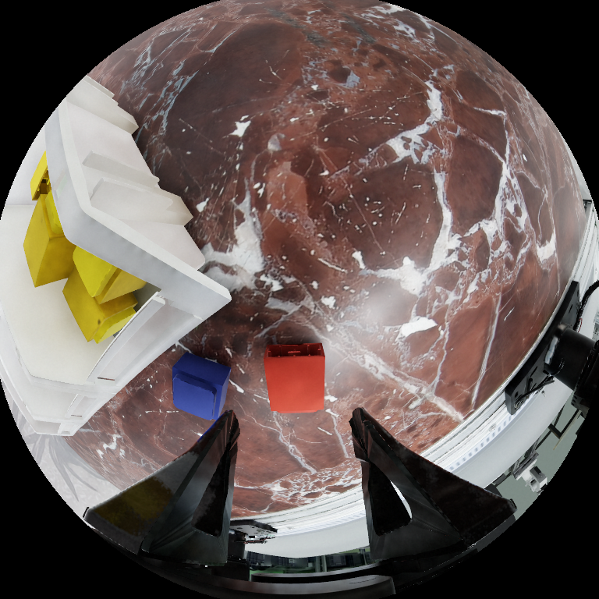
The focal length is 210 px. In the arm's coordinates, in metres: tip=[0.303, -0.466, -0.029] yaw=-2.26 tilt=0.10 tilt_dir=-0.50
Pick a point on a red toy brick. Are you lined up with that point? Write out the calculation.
Red toy brick: at (293, 392)
Going straight down, the gripper lands at: (293, 393)
Error right in the picture: about 0.001 m
Error up in the picture: about 0.001 m
Picture right, in the arm's axes = (cos(yaw), sin(yaw)) = (cos(-2.26), sin(-2.26)) = (-0.636, -0.772)
Picture up, in the arm's axes = (-sin(yaw), cos(yaw)) = (0.772, -0.636)
Move = error right * picture right + error up * picture up = 0.001 * (-0.636, -0.772) + 0.001 * (0.772, -0.636) = (0.000, -0.001) m
New position = tip + move = (0.303, -0.466) + (0.000, -0.001) = (0.303, -0.467) m
Distance to move = sqrt(0.000^2 + (-0.001)^2) = 0.001 m
Lined up (within 0.02 m)? 0.001 < 0.02, so yes
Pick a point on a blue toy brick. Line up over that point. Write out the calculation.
Blue toy brick: at (192, 376)
Going straight down, the gripper lands at: (293, 393)
Error right in the picture: about -0.056 m
Error up in the picture: about 0.012 m
Picture right, in the arm's axes = (cos(yaw), sin(yaw)) = (cos(-2.26), sin(-2.26)) = (-0.636, -0.772)
Picture up, in the arm's axes = (-sin(yaw), cos(yaw)) = (0.772, -0.636)
Move = error right * picture right + error up * picture up = -0.056 * (-0.636, -0.772) + 0.012 * (0.772, -0.636) = (0.045, 0.036) m
New position = tip + move = (0.303, -0.466) + (0.045, 0.036) = (0.348, -0.430) m
Distance to move = sqrt(0.045^2 + 0.036^2) = 0.058 m
Lined up before the move (within 0.02 m)? 0.058 >= 0.02, so no
